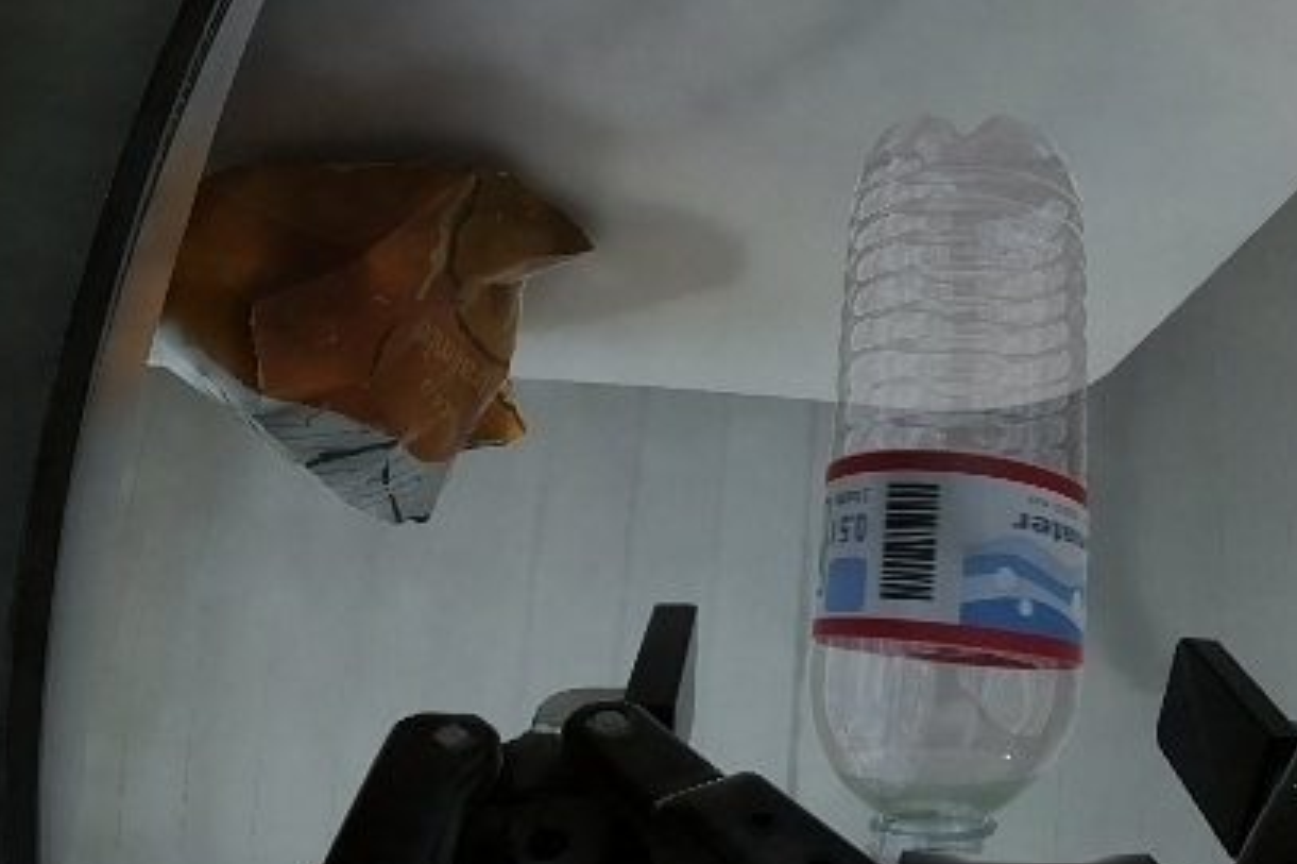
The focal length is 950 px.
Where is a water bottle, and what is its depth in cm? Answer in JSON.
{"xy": [922, 489], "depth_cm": 19.6}
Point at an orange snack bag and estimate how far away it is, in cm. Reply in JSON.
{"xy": [313, 323], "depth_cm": 24.5}
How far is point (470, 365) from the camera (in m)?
0.313
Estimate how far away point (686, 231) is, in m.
0.296
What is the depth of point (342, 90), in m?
0.219
